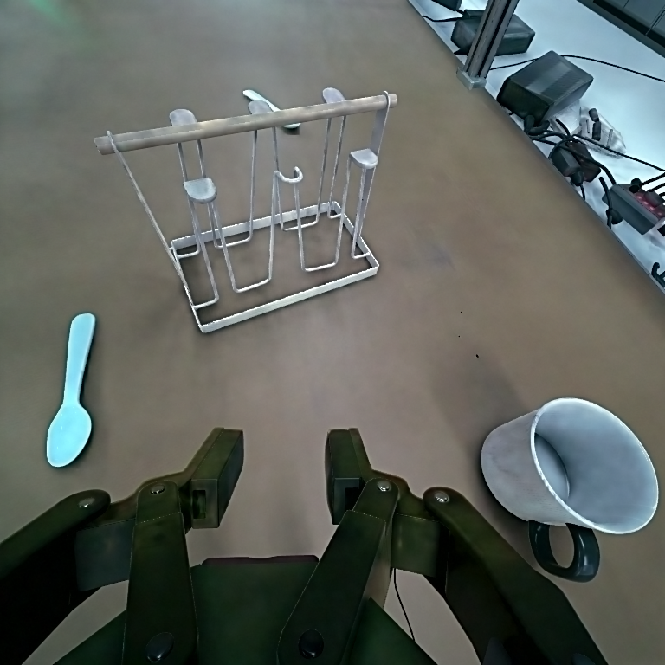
the white cup rack seen at (182, 120)-the power supply seen at (517, 93) closer to camera	The white cup rack
real distance the surface at (658, 530) to the power supply seen at (517, 93)	30.9 inches
farther of the surface at (29, 278) and the blue spoon seen at (67, 425)	The surface at (29, 278)
foreground pick, the surface at (28, 430) vs the surface at (594, 328)	The surface at (28, 430)
the surface at (414, 422) z-depth	12.7 inches
distant one of the surface at (658, 530), the surface at (646, 335)	The surface at (646, 335)
the white cup rack seen at (182, 120) to the blue spoon seen at (67, 425) dist	11.3 inches
